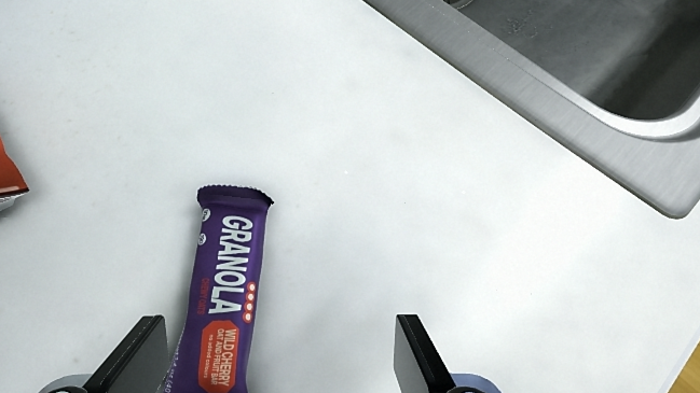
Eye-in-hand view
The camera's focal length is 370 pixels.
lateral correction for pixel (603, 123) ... Right
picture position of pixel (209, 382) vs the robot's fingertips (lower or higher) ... Lower
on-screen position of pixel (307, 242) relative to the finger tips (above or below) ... Above
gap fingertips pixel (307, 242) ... 9.5 cm
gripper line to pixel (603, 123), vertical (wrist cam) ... Up by 7.3 cm
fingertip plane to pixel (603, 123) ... 13.9 cm
